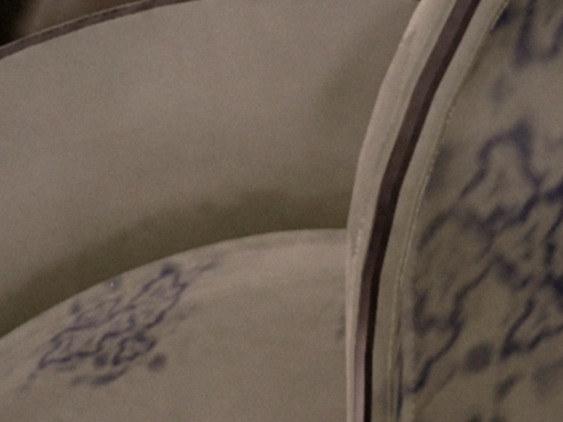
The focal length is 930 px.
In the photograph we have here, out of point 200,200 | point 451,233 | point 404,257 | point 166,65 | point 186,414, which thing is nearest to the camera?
point 404,257

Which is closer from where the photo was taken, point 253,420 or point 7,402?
point 7,402

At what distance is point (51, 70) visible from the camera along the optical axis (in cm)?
14.4

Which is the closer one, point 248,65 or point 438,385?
point 438,385

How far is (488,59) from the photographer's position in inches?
2.70

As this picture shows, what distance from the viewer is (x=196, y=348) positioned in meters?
0.190

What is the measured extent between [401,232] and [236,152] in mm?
120

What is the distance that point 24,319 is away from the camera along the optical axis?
0.569 feet

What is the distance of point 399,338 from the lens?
0.074 m

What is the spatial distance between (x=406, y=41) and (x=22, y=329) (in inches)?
4.52

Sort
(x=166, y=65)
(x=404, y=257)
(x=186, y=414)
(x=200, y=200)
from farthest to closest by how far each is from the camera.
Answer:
(x=186, y=414), (x=200, y=200), (x=166, y=65), (x=404, y=257)

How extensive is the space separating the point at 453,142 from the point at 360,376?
2.2cm

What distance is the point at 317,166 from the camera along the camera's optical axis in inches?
7.21

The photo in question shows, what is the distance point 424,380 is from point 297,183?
4.14 inches

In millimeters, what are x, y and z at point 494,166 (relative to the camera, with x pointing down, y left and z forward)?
(-4, -17, 75)

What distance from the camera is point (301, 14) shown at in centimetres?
16.0

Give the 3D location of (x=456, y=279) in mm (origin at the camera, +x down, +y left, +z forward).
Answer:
(6, -15, 78)

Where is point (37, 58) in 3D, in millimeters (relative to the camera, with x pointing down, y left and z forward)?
(-23, 37, 142)

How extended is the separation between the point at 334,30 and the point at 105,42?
42 mm

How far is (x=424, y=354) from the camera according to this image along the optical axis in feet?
0.260

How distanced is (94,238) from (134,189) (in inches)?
0.47

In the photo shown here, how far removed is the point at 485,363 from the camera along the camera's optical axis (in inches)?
3.38

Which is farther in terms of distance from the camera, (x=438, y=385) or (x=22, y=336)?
(x=22, y=336)
